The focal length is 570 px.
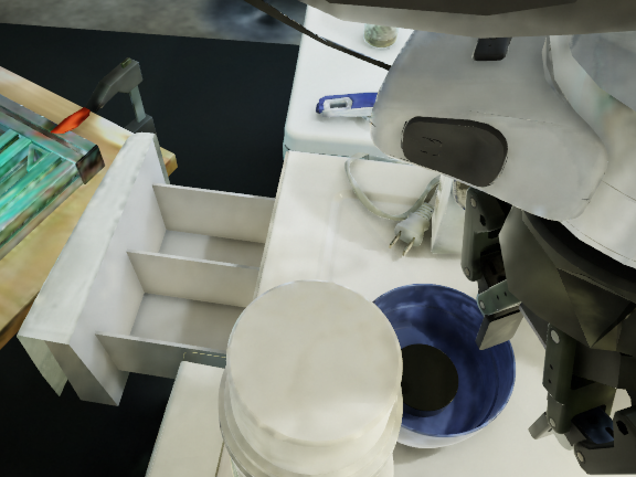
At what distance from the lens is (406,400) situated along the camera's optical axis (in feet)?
1.291

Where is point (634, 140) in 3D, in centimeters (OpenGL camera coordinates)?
(7.1, 2.2, -13.2)

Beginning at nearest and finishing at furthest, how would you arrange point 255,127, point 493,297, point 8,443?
point 493,297
point 8,443
point 255,127

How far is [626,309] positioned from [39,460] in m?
1.472

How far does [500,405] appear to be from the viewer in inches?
14.43

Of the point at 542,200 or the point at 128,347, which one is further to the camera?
the point at 128,347

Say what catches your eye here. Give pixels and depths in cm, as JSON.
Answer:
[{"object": "clothes iron power cord", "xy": [366, 202], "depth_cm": 49.7}]

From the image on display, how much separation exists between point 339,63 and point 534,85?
0.608m

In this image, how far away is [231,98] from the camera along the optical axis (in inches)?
80.79

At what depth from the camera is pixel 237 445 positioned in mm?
208

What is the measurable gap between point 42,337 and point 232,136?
1.586m

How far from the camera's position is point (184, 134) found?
76.66 inches

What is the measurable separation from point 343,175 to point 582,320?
0.345 metres

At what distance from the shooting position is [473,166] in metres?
0.168

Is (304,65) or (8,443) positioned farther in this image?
(8,443)

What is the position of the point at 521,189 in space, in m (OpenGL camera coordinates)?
(0.057, 0.014, -0.163)

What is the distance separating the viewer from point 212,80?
6.906ft

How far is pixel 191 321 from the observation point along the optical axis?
56.9 centimetres
